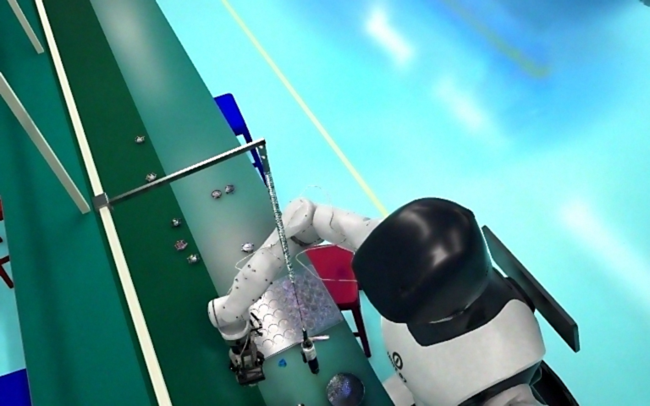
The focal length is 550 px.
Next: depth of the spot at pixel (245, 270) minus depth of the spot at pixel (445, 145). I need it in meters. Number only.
-1.71
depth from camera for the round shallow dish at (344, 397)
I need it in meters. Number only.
1.58
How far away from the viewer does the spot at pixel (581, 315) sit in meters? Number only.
2.43
